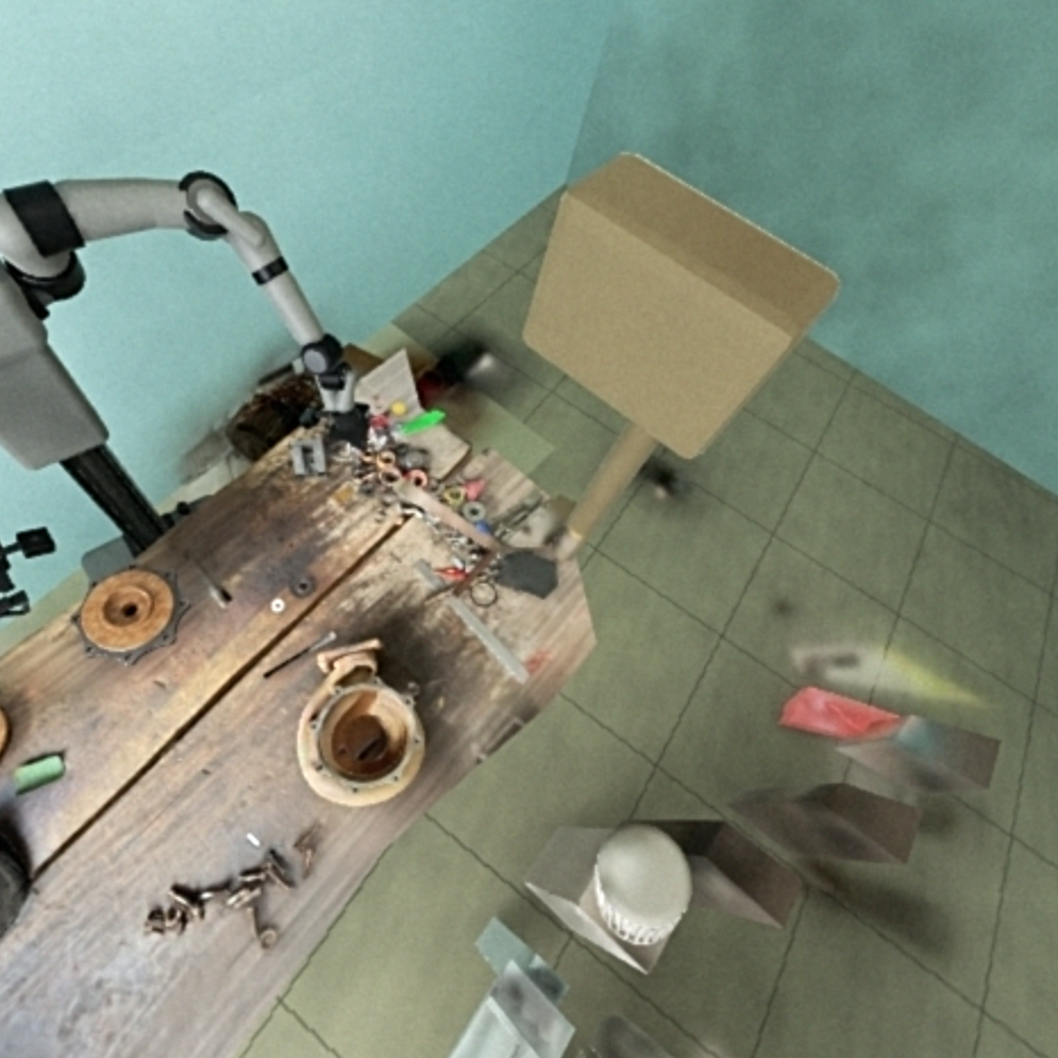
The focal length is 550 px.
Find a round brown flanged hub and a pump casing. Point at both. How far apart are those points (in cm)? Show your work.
Round brown flanged hub: at (135, 630), depth ≈ 97.9 cm
Pump casing: at (334, 741), depth ≈ 97.4 cm
Offset in the image plane ≈ 40.7 cm
Depth offset = 97.9 − 97.4 = 0.5 cm
Straight-line distance = √(offset in the image plane² + depth offset²) = √(40.7² + 0.5²) = 40.7 cm
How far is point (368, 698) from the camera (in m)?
1.007
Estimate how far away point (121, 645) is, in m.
0.965
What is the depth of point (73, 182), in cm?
78.0
